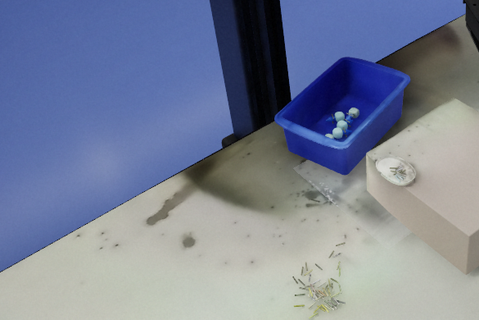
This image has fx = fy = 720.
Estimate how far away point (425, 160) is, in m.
0.75
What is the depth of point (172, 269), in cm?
73.6
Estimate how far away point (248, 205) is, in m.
0.80
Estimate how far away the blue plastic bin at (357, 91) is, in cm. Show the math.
Physical size ≈ 15.4 cm
Edges: (301, 156), (384, 65)
Size in pixels = √((384 - 301)² + (156 - 65)²) = 123 px
Distance from the camera = focal length · physical size / size in pixels = 720 · 15.4 / 123 = 90.1 cm
